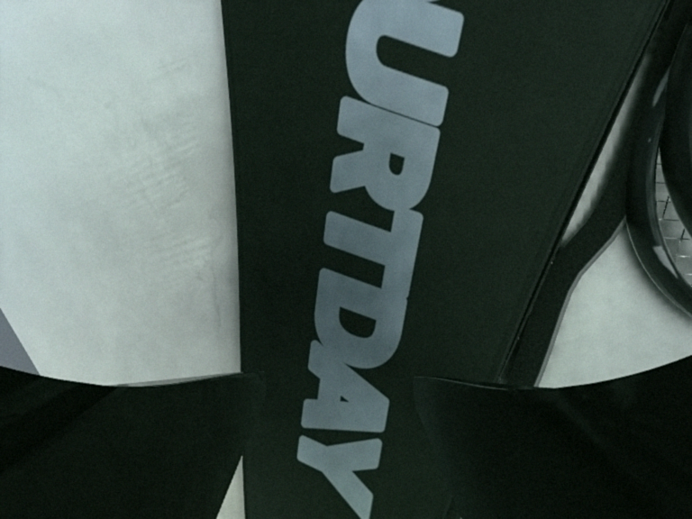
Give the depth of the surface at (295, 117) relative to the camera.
Roughly 9.9 centimeters

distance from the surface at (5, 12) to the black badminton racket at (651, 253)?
Roughly 35.7 centimeters

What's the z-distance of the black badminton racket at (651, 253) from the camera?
Roughly 9.5 centimeters

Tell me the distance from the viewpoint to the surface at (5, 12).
Roughly 10.9 centimeters

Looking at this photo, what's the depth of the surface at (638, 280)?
Roughly 10.4 centimeters

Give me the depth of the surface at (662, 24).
Roughly 8.9 centimeters

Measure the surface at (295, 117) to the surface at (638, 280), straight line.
Roughly 19.6 centimeters

